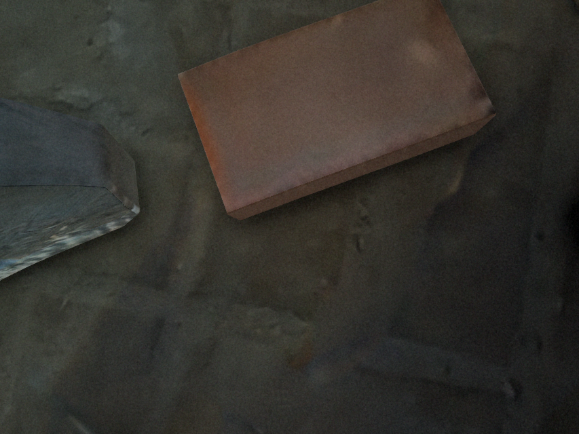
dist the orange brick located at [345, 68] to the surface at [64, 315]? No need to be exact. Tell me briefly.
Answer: Looks like 23 cm.
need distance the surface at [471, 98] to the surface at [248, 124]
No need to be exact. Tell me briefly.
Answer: 12 cm or so.
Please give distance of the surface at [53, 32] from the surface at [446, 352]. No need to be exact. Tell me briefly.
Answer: The distance is about 34 cm.
